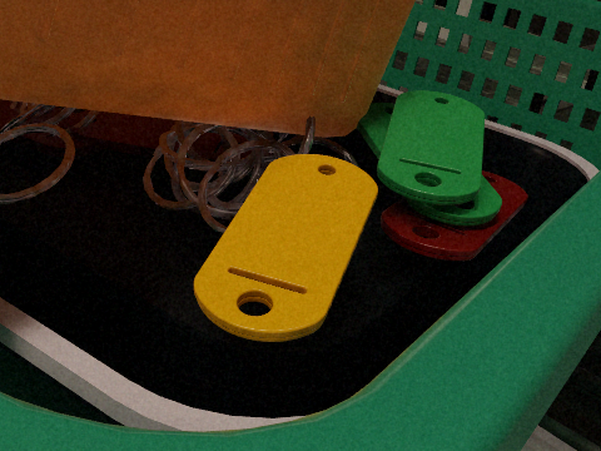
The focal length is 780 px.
(1) Measure how much further back the spot at pixel (147, 152) is relative to the spot at pixel (540, 262). Report lengths in metres.
Solution: 0.091 metres
(2) Which is further into the scene, the spot at pixel (556, 331) or the spot at pixel (385, 157)?
Solution: The spot at pixel (385, 157)
(3) Checking: how far is the spot at pixel (268, 171) from my camera right now, in metres?
Solution: 0.148 metres
